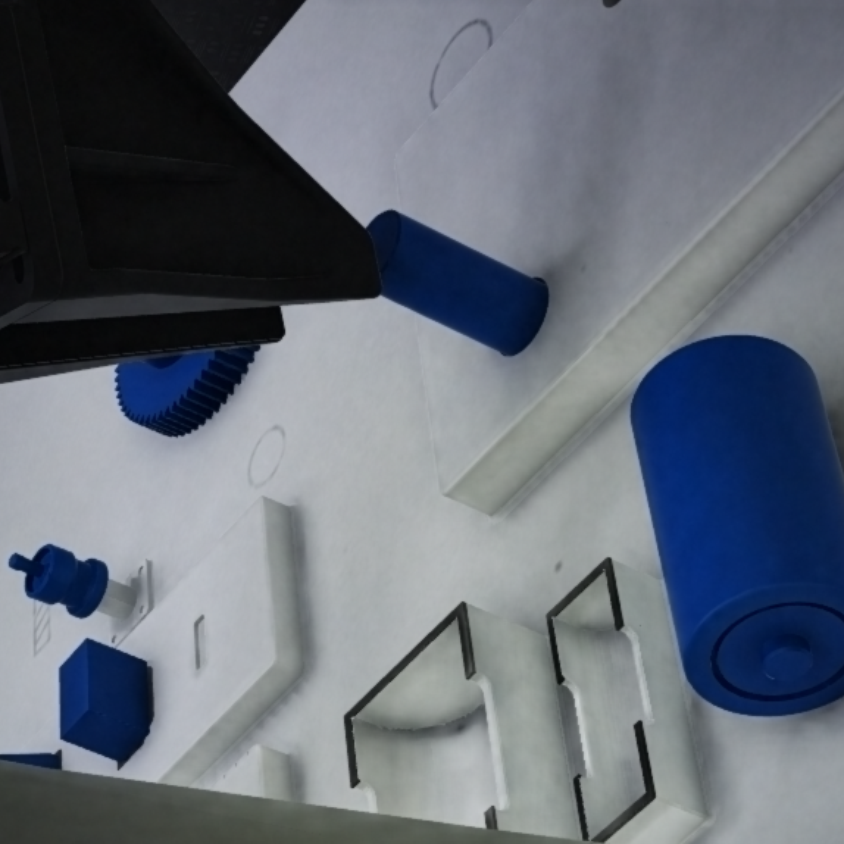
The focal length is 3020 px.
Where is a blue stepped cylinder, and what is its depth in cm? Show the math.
Location: (62, 572)
Edges: (8, 562), (104, 594)
Apparent size = √((104 − 8)² + (594 − 562)²) = 101 px
Actual size ≈ 2.4 cm
Depth = focal length × actual size ÷ apparent size = 3020 × 2.4 ÷ 101 = 71.8 cm
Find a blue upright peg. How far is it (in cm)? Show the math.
Location: (456, 297)
Edges: (432, 320), (468, 247)
Apparent size = √((468 − 432)² + (320 − 247)²) = 81 px
Actual size ≈ 1.6 cm
Depth = focal length × actual size ÷ apparent size = 3020 × 1.6 ÷ 81 = 59.7 cm
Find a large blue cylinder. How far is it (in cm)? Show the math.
Location: (732, 497)
Edges: (699, 341), (802, 713)
Apparent size = √((802 − 699)² + (713 − 341)²) = 386 px
Actual size ≈ 6.5 cm
Depth = focal length × actual size ÷ apparent size = 3020 × 6.5 ÷ 386 = 50.9 cm
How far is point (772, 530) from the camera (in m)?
0.48
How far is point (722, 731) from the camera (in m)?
0.52
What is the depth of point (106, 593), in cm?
72.0
